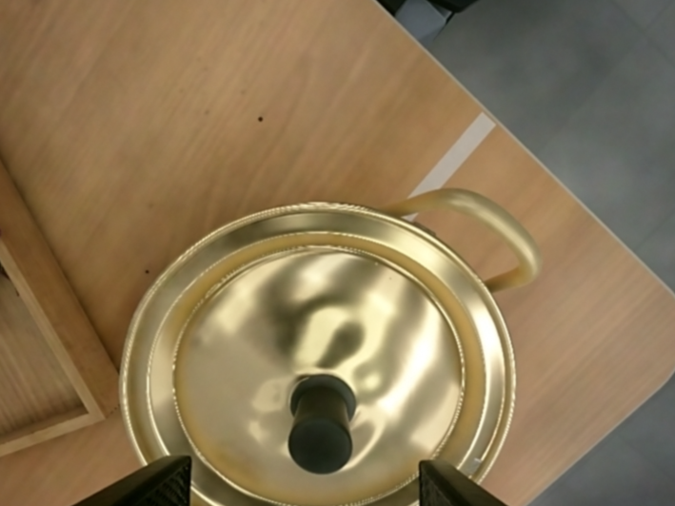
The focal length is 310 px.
range to the gold pot lid @ (349, 381) (cm)	13
nearest pick (the surface at (326, 394), the surface at (185, 8))	surface at (326, 394)
the surface at (185, 8) → the surface at (524, 414) length (cm)	34
farther one between the surface at (540, 104) and the surface at (524, 414)	surface at (540, 104)
estimated depth of the surface at (447, 386) (cm)	14
